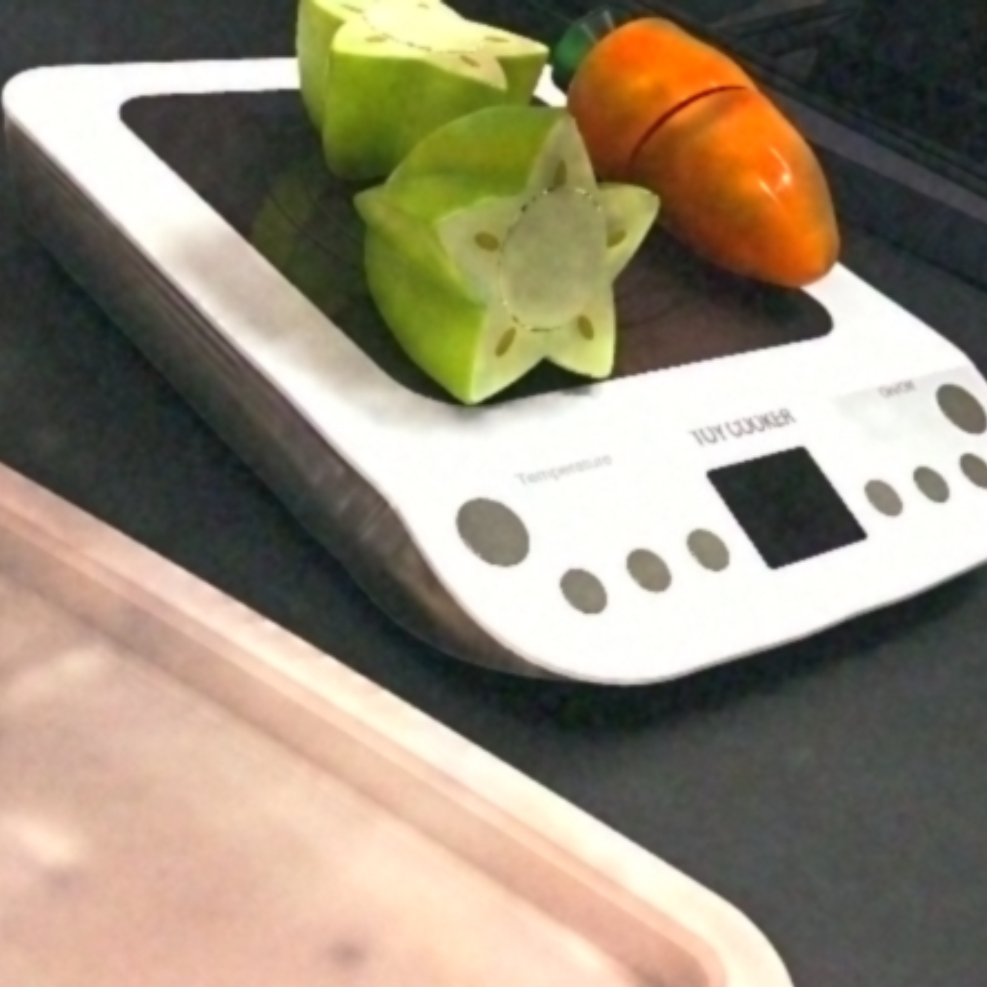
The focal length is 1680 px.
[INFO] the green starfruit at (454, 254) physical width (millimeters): 50
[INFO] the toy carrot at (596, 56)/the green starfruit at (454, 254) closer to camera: green starfruit
